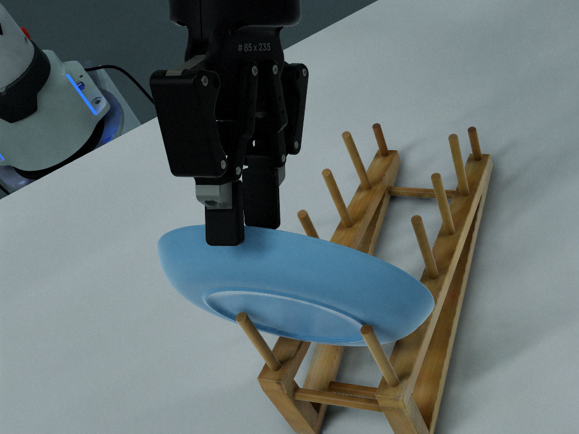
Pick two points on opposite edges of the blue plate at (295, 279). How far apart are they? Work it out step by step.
True span ≈ 18.4 cm
Edge pixels: (157, 254), (427, 316)
Span in the image = √((427 − 157)² + (316 − 254)²) = 277 px
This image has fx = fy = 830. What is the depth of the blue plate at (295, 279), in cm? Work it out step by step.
Depth = focal length × true span ÷ span in the image = 830 × 18.4 ÷ 277 = 55.1 cm
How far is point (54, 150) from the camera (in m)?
1.18
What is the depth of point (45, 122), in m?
1.16
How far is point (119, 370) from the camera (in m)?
0.80
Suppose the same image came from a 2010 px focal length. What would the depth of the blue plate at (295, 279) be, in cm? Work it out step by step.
Depth = focal length × true span ÷ span in the image = 2010 × 18.4 ÷ 277 = 133.5 cm
